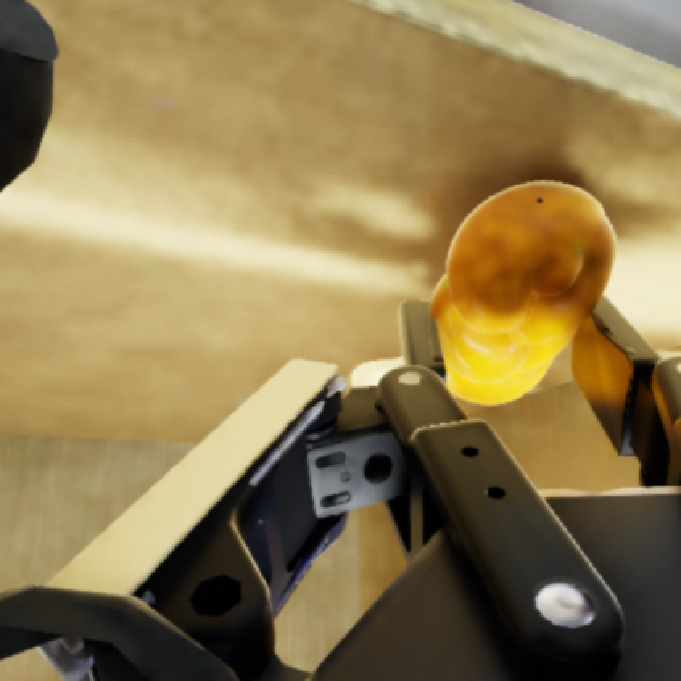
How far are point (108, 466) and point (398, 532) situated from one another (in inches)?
13.40

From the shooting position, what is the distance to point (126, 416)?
0.36m

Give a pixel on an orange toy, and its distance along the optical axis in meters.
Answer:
(520, 243), 0.127 meters

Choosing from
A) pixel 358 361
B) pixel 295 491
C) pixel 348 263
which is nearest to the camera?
pixel 295 491

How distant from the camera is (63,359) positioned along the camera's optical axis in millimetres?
263

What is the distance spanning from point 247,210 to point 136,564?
0.09 metres

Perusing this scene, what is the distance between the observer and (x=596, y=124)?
0.397 feet

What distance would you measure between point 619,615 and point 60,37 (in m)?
0.10

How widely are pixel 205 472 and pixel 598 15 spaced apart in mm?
110

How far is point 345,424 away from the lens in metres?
0.12

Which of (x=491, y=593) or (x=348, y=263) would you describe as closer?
(x=491, y=593)

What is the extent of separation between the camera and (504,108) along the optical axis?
11.6 cm

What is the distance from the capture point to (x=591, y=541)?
0.289ft

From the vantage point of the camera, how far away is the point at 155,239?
0.17 metres

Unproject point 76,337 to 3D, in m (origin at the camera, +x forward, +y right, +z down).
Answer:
(0.237, -0.089, -0.001)

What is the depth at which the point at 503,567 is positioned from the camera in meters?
0.08

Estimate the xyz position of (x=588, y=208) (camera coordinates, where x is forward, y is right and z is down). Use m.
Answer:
(0.131, 0.049, -0.026)

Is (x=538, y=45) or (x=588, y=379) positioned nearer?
(x=538, y=45)
